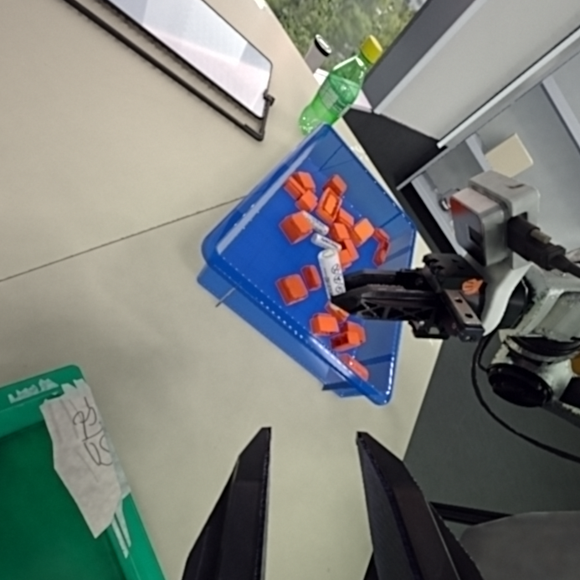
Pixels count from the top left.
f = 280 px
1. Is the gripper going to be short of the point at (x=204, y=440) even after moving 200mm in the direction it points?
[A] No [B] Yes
[A] No
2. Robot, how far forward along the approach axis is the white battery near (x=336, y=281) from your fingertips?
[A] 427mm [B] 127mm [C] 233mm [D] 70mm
[B] 127mm
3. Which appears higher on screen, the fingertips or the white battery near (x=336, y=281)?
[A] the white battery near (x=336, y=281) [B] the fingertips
[A] the white battery near (x=336, y=281)
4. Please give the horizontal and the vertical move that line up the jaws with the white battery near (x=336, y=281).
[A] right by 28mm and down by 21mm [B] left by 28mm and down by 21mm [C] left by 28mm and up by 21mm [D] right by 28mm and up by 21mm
[D] right by 28mm and up by 21mm
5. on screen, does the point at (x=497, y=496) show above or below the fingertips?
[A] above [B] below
[B] below
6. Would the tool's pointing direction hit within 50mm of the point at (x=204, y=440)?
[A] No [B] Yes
[A] No
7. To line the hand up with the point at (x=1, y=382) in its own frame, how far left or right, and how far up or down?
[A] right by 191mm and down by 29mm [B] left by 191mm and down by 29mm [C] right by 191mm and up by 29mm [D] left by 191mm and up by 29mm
[B] left by 191mm and down by 29mm
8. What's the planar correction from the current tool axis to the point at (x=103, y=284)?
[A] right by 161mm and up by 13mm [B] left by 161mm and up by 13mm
[B] left by 161mm and up by 13mm
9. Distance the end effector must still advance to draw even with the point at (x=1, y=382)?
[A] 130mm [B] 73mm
[B] 73mm
